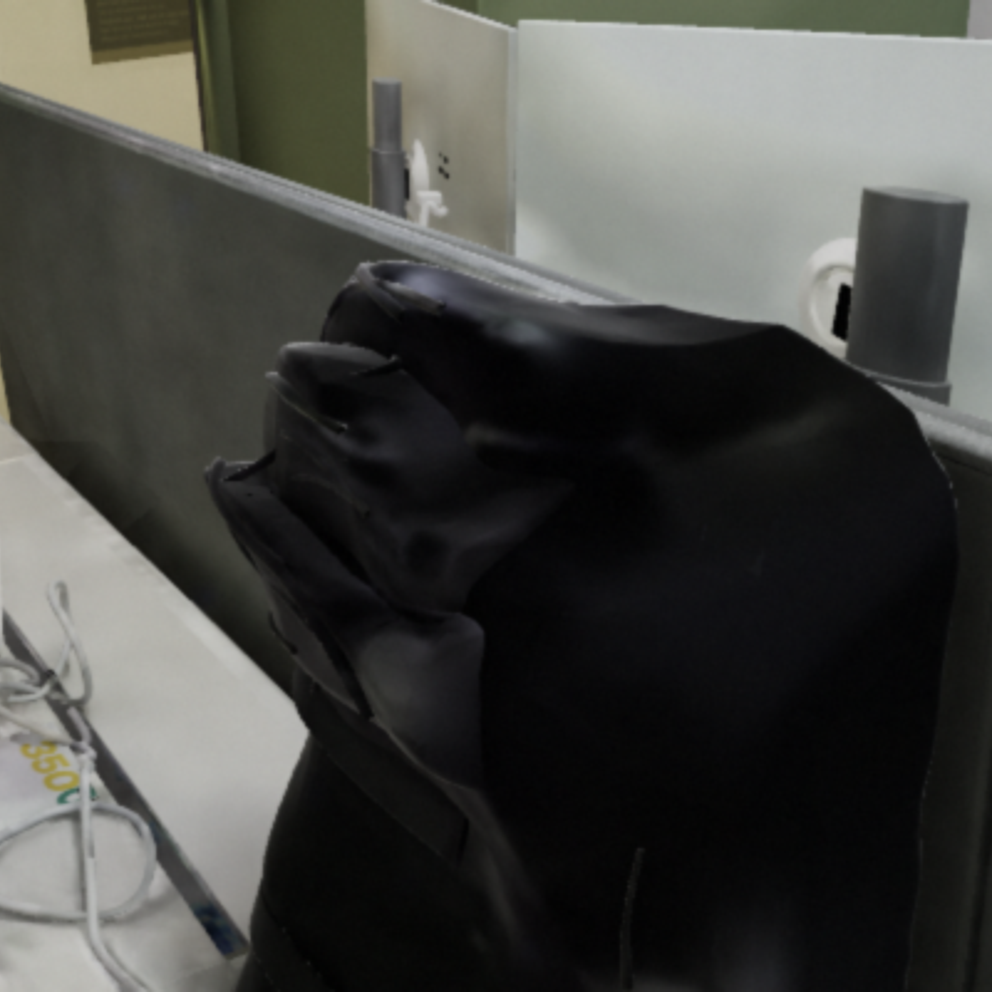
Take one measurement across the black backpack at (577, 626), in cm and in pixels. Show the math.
Actual size ~ 28.5 cm
Edge pixels: (268, 626), (949, 626)
Size in pixels = 949 - 268 = 681 px
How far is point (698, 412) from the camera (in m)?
0.57
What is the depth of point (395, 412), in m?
0.62
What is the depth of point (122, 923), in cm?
97.0
